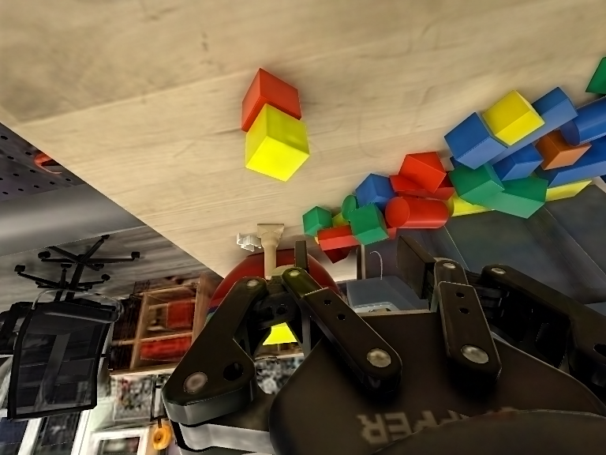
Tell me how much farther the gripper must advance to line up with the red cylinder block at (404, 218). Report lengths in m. 0.078 m more.
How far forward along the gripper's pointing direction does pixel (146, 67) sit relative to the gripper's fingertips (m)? Looks like 0.038 m.
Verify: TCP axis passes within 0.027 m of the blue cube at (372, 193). No.
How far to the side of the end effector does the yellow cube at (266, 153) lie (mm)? 52 mm left or so.
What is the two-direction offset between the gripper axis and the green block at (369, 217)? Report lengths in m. It's 0.038 m right and 0.010 m down.
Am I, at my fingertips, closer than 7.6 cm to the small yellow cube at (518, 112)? No.
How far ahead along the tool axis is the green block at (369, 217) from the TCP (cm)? That'd be 9.3 cm.
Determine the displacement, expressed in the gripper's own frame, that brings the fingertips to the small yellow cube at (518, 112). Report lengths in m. Go 0.131 m right, 0.084 m up and 0.055 m forward.
